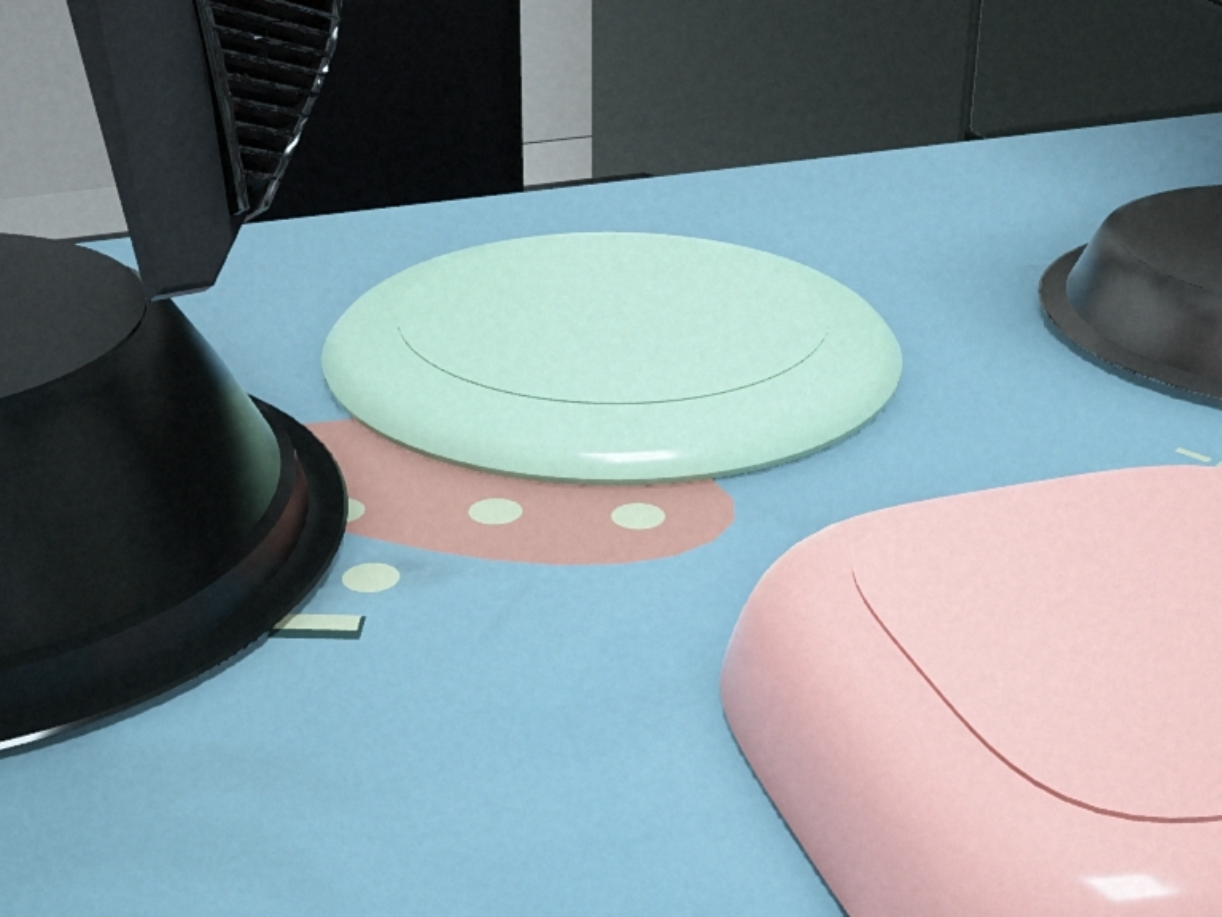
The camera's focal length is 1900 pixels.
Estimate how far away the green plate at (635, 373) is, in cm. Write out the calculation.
True size ≈ 13.4 cm
Opposite edges: (321, 358), (901, 358)
Size in pixels = 901 - 321 = 580 px
Depth = focal length * true size / size in pixels = 1900 * 13.4 / 580 = 43.9 cm
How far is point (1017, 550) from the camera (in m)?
0.32
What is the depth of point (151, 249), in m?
0.29
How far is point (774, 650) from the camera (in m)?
0.31
